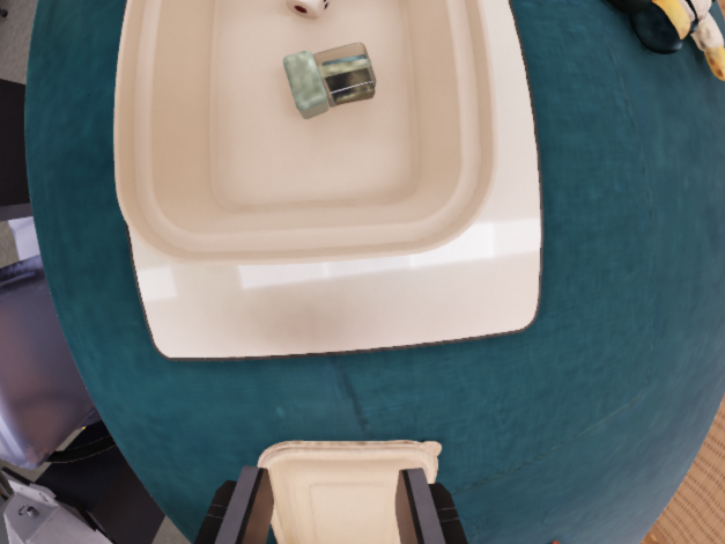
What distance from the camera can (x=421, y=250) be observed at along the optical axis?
0.307 ft

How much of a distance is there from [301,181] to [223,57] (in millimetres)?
77

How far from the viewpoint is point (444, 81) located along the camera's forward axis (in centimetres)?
10.1

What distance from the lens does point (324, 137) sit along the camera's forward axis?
139 millimetres

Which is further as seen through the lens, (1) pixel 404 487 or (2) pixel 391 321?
(2) pixel 391 321

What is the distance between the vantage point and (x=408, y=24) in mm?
124

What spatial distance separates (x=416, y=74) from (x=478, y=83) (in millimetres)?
48

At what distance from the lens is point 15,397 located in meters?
0.18

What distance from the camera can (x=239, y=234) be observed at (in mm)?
100

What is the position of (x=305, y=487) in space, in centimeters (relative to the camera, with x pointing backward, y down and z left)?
(-18.7, 14.8, 3.7)

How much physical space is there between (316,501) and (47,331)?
0.36m

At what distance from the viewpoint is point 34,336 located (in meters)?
0.23

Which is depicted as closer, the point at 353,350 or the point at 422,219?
the point at 422,219

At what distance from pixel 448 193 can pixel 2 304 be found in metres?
0.42

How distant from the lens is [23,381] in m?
0.20

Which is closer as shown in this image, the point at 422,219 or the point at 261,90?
the point at 422,219

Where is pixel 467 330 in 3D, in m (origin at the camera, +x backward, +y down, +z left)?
(-0.165, 0.031, -0.056)
